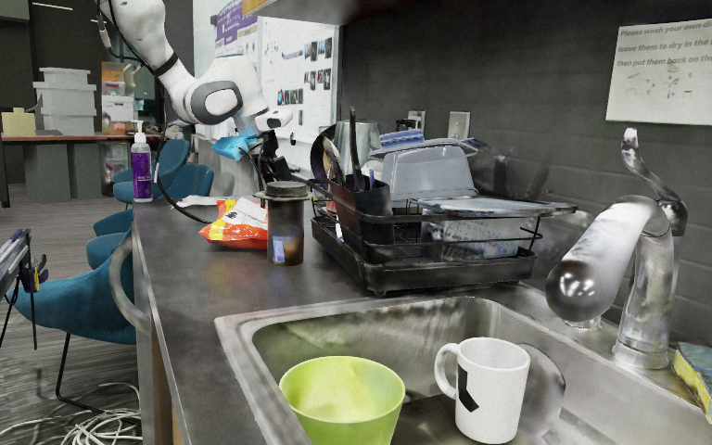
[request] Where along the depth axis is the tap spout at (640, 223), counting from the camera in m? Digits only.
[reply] 0.38
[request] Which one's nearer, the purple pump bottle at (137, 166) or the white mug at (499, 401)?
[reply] white mug
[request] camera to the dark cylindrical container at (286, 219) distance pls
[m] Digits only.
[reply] 0.85
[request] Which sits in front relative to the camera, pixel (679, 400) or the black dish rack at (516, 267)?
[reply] pixel (679, 400)
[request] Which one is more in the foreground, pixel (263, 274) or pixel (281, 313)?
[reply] pixel (281, 313)
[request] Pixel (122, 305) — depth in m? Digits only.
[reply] 0.88
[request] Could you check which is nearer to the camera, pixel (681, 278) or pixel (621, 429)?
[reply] pixel (621, 429)
